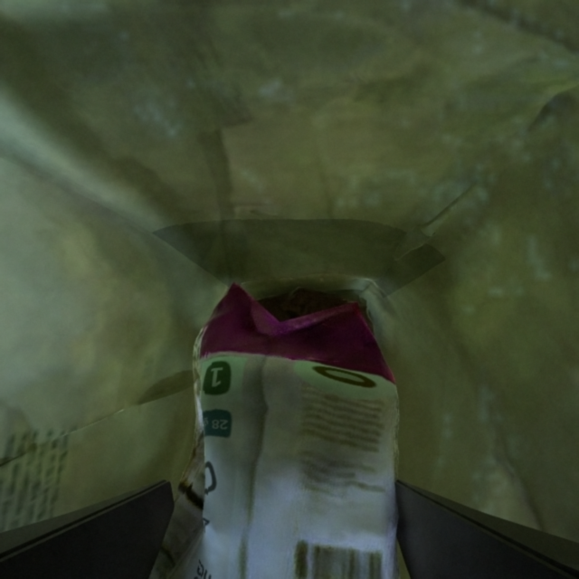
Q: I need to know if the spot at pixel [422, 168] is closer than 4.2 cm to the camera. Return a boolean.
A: False
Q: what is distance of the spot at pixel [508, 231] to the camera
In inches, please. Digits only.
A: 3.9
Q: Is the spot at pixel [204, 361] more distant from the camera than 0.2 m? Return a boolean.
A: False
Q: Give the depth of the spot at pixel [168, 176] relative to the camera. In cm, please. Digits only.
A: 10.1
